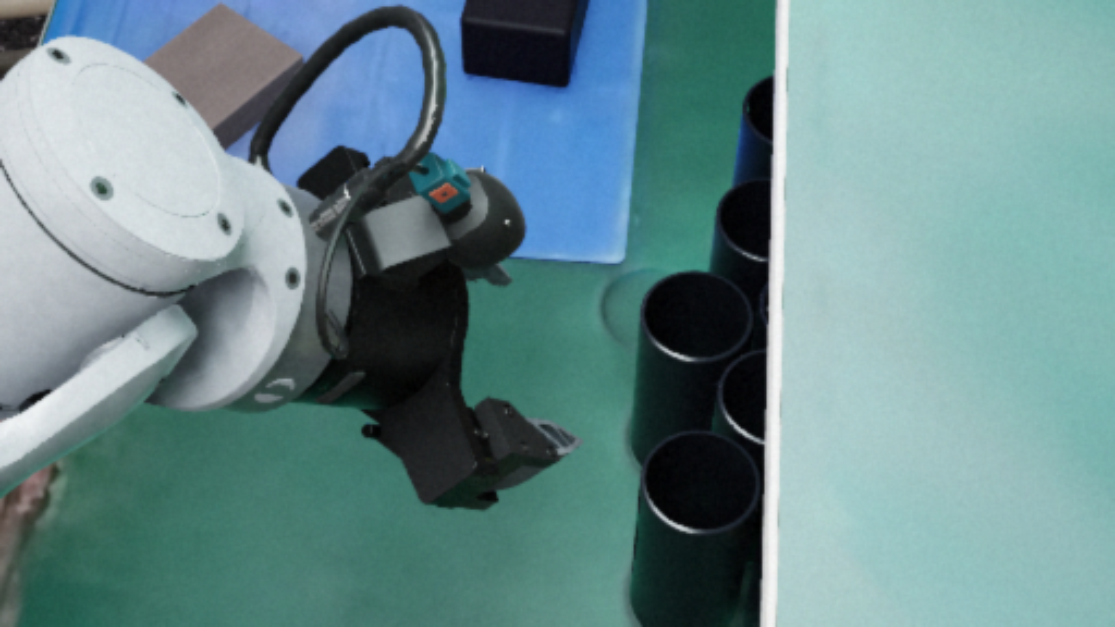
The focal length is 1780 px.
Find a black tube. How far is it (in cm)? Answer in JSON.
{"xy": [697, 547], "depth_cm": 75.7}
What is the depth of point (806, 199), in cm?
49.8
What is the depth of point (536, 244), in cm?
97.5
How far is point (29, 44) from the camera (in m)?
2.292
